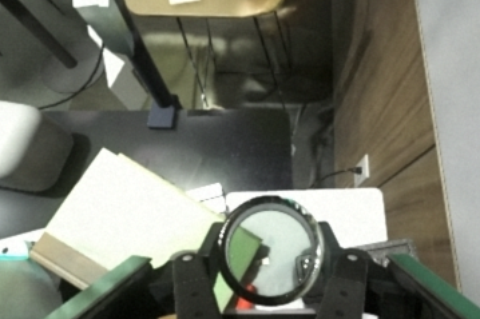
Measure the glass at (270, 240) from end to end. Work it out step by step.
True size ≈ 5.2 cm
Endpoints: (270, 194), (270, 306)
Apparent size = 306 − 194 = 112 px
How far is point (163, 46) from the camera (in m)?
1.689
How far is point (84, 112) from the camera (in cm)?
45.1
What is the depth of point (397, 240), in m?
0.284
